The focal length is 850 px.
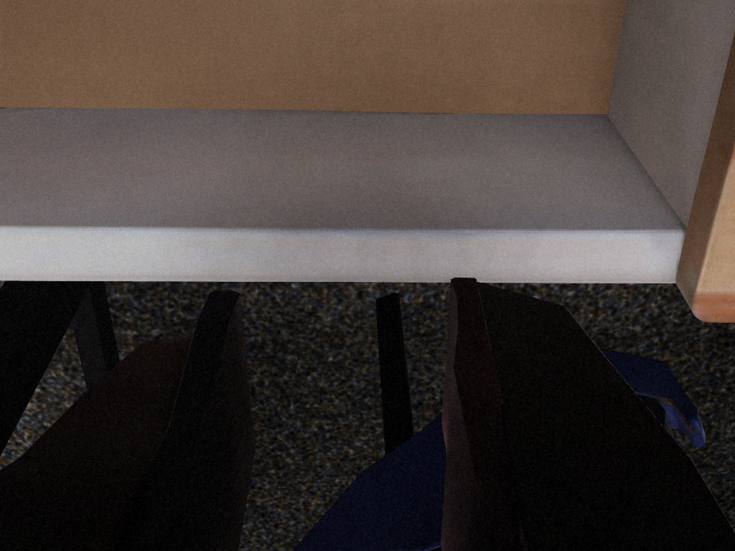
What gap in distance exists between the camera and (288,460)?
91.7 cm

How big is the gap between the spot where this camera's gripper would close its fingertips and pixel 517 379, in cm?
2.6

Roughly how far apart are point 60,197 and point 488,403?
145mm

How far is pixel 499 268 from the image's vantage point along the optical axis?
186mm

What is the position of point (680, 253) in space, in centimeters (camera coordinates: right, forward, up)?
(6.8, 18.5, 0.5)

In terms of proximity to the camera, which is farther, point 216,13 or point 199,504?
point 216,13

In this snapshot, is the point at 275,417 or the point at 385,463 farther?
the point at 275,417

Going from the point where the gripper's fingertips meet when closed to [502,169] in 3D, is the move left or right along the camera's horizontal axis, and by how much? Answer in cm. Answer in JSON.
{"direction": "right", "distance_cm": 3.5}

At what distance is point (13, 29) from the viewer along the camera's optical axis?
0.741ft

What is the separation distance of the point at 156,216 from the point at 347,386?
2.272ft

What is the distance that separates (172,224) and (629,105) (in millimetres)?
121

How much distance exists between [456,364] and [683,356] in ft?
2.750

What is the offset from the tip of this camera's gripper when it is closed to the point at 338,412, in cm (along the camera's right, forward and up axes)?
(-2.8, 78.7, -13.1)

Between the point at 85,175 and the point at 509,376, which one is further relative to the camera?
the point at 85,175

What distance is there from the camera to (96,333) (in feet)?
2.086

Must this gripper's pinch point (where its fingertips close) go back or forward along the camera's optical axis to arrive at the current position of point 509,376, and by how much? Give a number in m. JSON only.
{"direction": "back", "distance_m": 0.020}

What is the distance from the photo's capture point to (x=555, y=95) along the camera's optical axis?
235 mm

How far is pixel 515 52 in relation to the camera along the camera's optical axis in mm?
229

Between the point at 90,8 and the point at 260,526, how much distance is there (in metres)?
0.829

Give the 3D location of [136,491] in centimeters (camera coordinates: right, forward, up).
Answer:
(-1.7, 6.4, -1.6)

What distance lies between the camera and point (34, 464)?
68 millimetres

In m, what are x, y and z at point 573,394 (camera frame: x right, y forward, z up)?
(0.018, 0.074, -0.010)

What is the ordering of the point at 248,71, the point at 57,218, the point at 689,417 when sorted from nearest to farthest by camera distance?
the point at 57,218 → the point at 248,71 → the point at 689,417

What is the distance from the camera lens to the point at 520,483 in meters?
0.063

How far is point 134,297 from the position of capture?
80.3 centimetres

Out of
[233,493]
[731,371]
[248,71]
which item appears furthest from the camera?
[731,371]

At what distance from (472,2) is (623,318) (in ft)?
2.143
